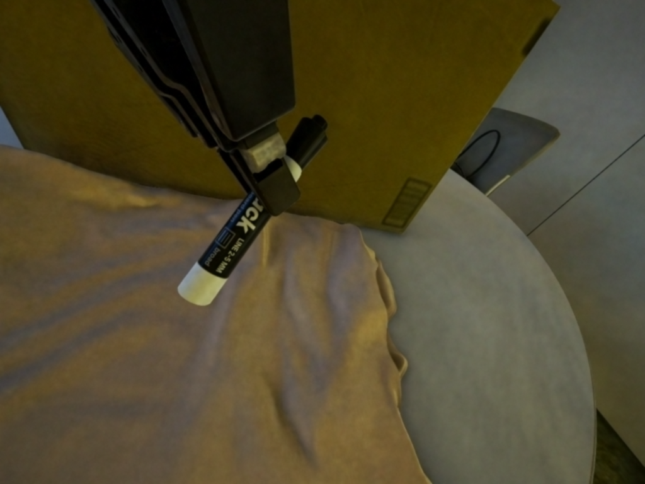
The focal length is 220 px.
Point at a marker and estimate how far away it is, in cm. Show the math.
Pixel: (222, 257)
Endpoints: (188, 301), (261, 205)
Size in the image = sqrt((261 - 188)**2 + (301 - 205)**2) = 121 px
Actual size ~ 6.1 cm
Distance = focal length * actual size / size in the image = 220 * 6.1 / 121 = 11.1 cm
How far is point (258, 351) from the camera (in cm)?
15.5
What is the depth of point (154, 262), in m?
0.187
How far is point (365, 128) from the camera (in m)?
0.238
